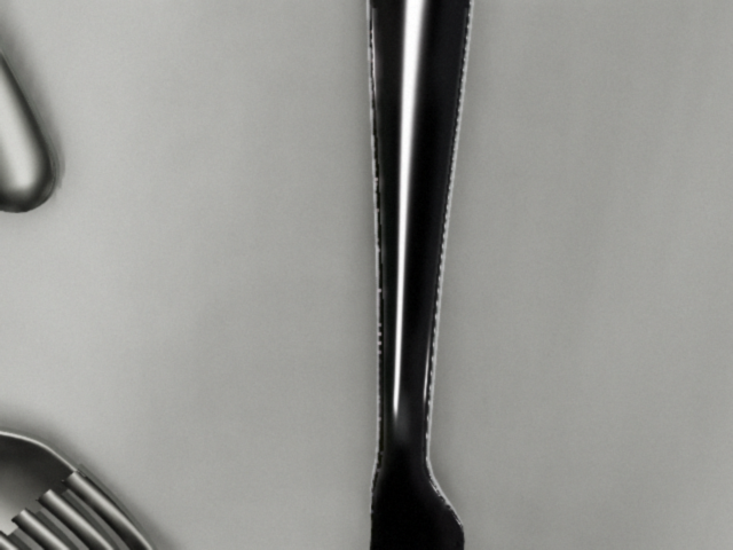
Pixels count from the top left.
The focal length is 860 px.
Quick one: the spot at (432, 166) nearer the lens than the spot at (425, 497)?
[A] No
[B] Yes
B
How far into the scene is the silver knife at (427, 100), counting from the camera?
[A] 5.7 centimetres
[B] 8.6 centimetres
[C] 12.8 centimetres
C
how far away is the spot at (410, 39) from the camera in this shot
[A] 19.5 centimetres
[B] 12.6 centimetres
B
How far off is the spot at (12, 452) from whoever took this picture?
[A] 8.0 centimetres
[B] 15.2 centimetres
B
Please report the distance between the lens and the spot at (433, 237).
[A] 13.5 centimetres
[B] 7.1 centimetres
A
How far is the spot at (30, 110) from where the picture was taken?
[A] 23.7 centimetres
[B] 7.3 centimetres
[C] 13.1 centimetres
C
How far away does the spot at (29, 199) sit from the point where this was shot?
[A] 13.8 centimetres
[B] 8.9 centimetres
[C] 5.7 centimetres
A
